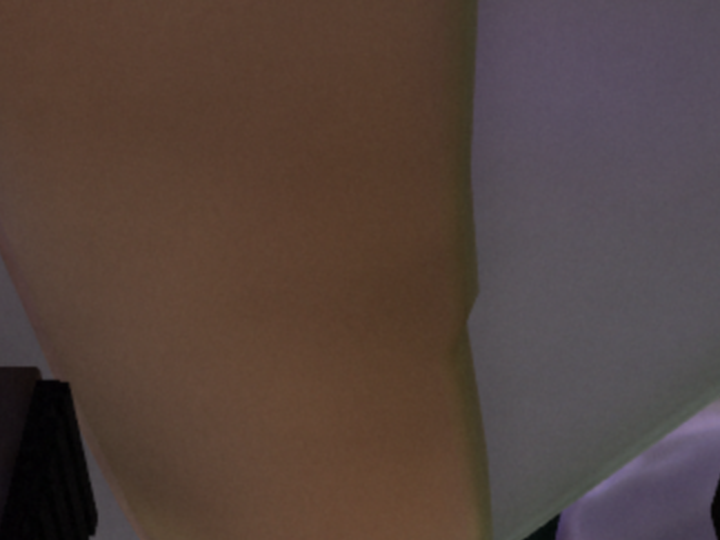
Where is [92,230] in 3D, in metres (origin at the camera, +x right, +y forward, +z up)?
(-0.029, 0.137, 0.004)

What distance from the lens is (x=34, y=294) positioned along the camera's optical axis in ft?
0.470

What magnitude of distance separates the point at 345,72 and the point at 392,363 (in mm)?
41

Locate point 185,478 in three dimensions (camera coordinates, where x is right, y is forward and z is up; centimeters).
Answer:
(-2.3, 16.6, -2.7)

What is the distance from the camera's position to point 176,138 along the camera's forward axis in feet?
0.425

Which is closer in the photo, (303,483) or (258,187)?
(258,187)

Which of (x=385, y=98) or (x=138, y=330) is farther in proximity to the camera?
(x=138, y=330)

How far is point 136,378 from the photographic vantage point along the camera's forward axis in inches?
6.02

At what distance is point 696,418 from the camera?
9.22 inches

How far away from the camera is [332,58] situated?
0.124 meters

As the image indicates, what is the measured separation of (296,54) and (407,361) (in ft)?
0.146

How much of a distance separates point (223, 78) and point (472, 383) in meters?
0.057

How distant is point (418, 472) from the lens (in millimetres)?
166

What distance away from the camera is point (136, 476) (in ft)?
0.541

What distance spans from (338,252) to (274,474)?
3.9cm

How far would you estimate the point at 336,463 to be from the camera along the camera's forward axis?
164 mm

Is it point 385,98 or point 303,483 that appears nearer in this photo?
point 385,98

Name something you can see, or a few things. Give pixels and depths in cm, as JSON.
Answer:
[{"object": "flat tan slab", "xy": [245, 278], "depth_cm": 14.3}]
